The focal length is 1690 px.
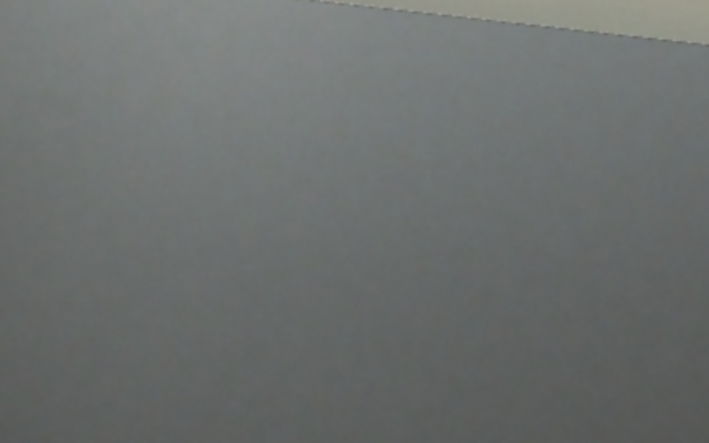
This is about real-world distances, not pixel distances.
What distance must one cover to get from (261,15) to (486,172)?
0.354ft

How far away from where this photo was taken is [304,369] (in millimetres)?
377

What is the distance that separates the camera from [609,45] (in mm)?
501

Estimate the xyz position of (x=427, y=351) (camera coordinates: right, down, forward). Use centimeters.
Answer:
(1.6, 2.9, 38.2)

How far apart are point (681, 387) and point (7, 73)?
219mm

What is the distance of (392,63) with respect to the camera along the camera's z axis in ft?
1.611

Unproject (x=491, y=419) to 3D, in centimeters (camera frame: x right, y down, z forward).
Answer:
(2.9, 4.2, 36.3)

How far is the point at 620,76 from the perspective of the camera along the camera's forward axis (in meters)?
0.486

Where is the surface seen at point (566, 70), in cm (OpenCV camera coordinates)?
(6.2, -4.4, 48.9)

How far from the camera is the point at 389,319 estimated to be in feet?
1.283

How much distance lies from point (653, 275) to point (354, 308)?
0.073 meters

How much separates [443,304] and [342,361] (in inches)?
1.23

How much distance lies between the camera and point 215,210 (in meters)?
0.428

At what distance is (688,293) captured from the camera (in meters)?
0.400

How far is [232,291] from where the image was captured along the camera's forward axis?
400mm

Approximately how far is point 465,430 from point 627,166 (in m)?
0.115

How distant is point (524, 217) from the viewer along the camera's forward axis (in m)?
0.426
